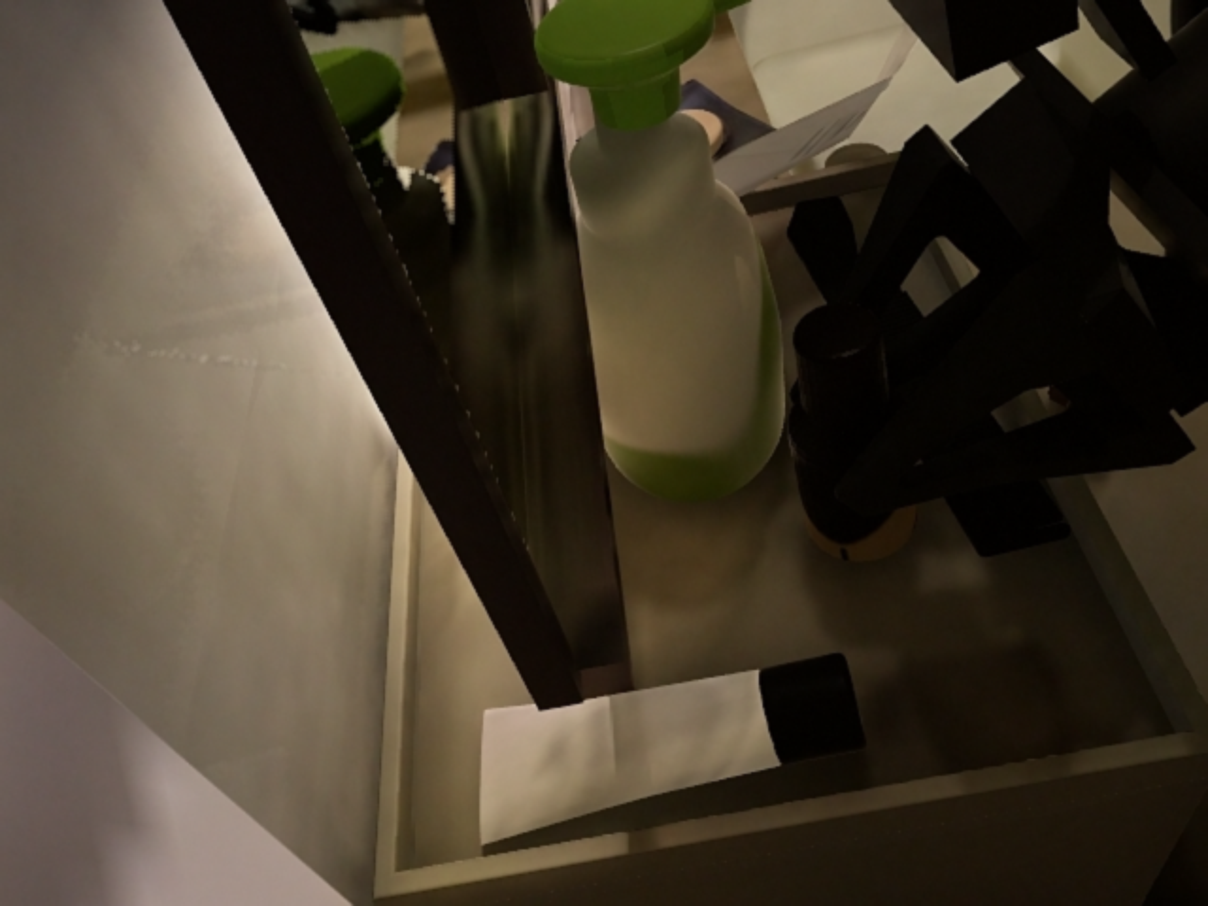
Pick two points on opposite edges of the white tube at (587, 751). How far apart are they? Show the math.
Physical size ≈ 7.8 cm
Edge pixels: (479, 778), (762, 708)
Size in the image = √((762 - 479)² + (778 - 708)²) = 292 px
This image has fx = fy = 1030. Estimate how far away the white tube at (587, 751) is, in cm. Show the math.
Depth = focal length × physical size / size in the image = 1030 × 7.8 / 292 = 27.5 cm
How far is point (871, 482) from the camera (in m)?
0.261
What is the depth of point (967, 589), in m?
0.286
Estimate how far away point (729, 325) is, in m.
0.278
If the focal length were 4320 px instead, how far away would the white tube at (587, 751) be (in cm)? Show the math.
Depth = focal length × physical size / size in the image = 4320 × 7.8 / 292 = 115.4 cm
